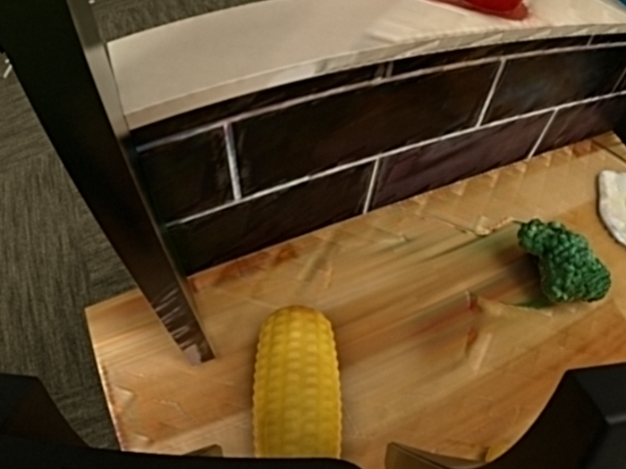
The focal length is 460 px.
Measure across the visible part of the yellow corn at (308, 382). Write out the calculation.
Real size ≈ 3.4 cm
Edges: (255, 382), (338, 382)
Apparent size = 338 − 255 = 83 px
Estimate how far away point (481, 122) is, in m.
0.216
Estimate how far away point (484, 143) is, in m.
0.235
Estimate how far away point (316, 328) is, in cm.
18.7
